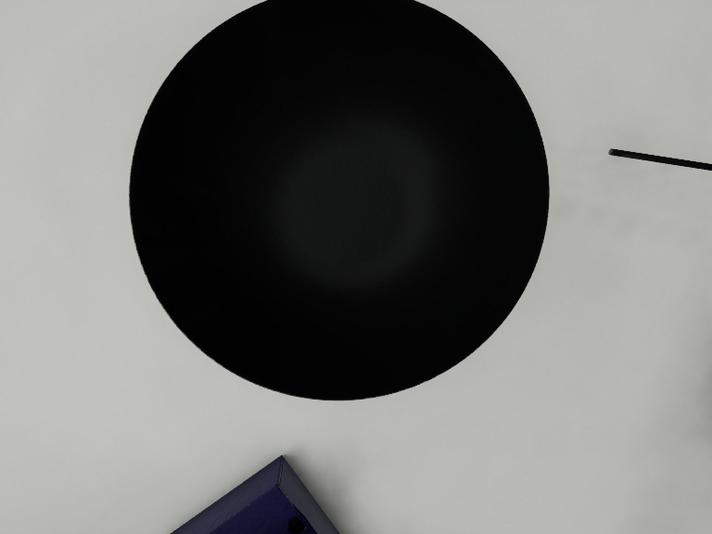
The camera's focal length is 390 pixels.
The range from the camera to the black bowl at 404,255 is 22.1 cm.
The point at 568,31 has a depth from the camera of 22.9 cm.
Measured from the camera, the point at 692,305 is 25.2 cm away.
